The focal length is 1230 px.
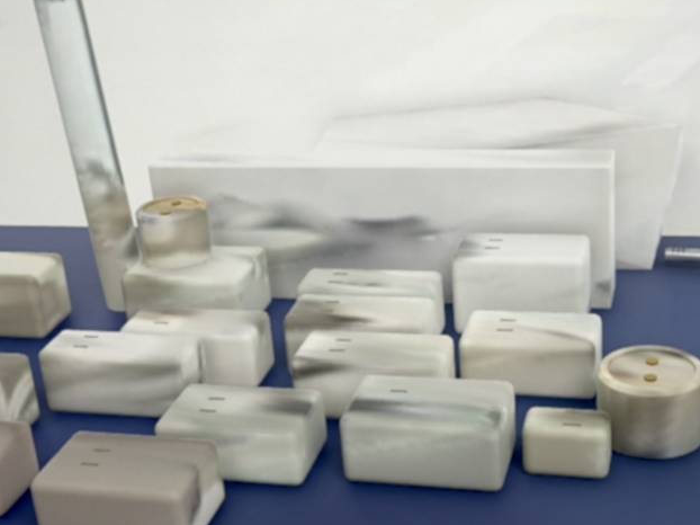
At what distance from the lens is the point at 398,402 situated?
0.476 m

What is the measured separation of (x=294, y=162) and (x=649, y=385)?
233 millimetres

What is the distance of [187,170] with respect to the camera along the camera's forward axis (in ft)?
2.096

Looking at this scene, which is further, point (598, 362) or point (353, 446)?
point (598, 362)

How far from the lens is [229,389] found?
50.8 centimetres

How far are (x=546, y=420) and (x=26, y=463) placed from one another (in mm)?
206

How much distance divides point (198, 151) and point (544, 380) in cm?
24.0

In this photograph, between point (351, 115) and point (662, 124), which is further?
point (351, 115)

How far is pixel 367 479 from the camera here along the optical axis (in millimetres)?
475

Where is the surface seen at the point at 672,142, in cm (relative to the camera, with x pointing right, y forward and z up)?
(16.7, 63.7, 6.2)

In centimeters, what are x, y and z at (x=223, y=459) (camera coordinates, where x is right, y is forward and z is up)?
(-5.0, 48.2, -7.7)

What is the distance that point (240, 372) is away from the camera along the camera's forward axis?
0.555 meters

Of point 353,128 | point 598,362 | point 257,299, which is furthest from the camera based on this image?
point 353,128

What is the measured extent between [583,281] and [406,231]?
9.8 cm

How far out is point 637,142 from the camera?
0.640m

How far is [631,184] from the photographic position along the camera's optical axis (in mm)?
643

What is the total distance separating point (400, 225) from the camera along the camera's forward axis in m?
0.619

